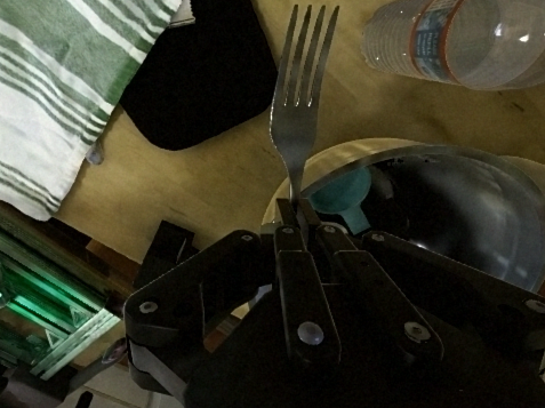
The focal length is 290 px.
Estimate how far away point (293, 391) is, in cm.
6.1
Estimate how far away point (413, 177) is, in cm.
33.7
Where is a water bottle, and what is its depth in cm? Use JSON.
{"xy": [506, 41], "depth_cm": 13.9}
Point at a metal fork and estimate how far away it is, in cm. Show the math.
Location: (299, 136)
Edge pixels: (271, 102), (317, 110)
Apparent size = √((317 − 271)² + (110 − 102)²) = 47 px
True size ≈ 2.6 cm
Distance from the camera = focal length × true size / apparent size = 290 × 2.6 / 47 = 16.0 cm
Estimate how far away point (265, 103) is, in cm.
30.7
